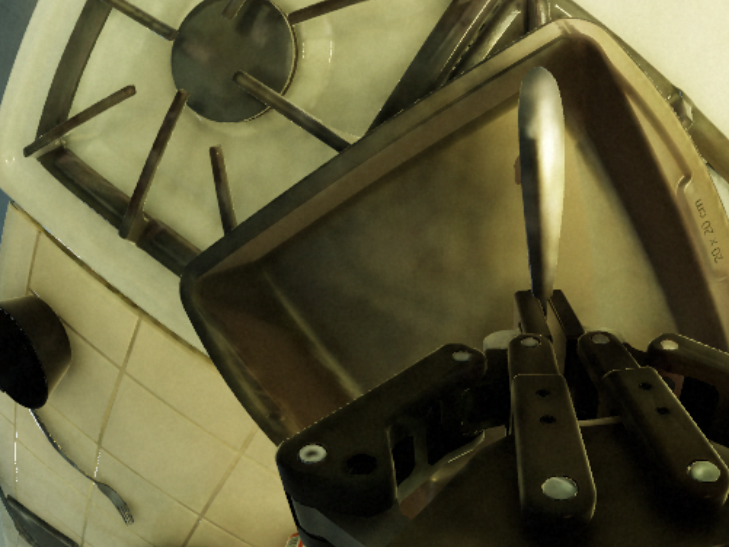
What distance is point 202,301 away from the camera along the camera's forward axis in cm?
21.7

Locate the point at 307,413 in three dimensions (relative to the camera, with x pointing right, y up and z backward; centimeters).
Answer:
(-3.0, -7.2, -23.9)

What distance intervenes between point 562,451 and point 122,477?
0.448 metres

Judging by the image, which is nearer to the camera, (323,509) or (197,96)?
(323,509)

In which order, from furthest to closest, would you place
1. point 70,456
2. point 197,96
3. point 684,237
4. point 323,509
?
point 70,456, point 197,96, point 684,237, point 323,509

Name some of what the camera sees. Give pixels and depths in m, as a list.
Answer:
- silver spoon (547, 175): 0.137 m
- small black container (29, 326): 0.299 m

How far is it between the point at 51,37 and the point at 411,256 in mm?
291

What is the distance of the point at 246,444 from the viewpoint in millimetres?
339

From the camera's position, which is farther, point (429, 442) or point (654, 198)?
point (654, 198)

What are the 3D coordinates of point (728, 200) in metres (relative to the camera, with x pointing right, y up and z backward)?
(0.227, 0.045, -0.235)

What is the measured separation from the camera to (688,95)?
0.211m

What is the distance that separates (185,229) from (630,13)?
0.982 feet

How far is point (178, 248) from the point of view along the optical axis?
289 mm

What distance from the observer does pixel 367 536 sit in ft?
0.248

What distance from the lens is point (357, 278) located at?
24.6 cm

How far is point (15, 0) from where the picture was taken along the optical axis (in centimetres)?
117.9

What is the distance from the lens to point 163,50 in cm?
27.9

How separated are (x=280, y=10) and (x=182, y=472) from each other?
1.167ft
